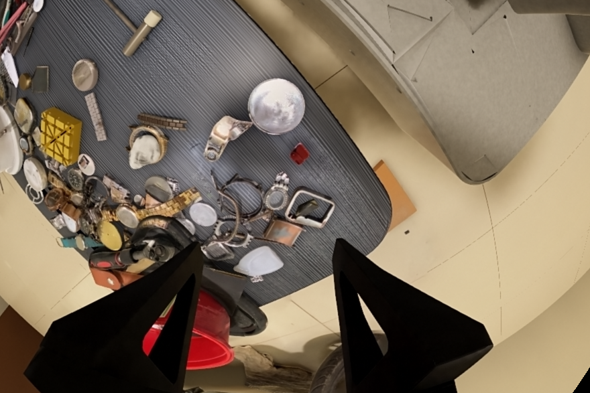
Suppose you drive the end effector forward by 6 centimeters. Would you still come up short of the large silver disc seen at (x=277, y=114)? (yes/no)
Yes.
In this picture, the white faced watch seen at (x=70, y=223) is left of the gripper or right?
Left.
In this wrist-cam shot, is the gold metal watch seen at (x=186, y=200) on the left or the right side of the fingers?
Left.
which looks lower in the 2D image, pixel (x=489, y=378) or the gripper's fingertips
Pixel (x=489, y=378).
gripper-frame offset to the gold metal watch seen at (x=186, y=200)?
Left 8.3 centimeters, then down 5.4 centimeters, then forward 12.2 centimeters.
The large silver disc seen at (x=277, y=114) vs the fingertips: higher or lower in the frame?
Higher.
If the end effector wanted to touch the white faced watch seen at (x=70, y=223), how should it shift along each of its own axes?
Left 25.7 centimeters, then down 10.0 centimeters, then forward 11.9 centimeters.
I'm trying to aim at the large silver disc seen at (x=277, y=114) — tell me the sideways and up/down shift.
Right 0.5 centimeters, then up 3.2 centimeters.
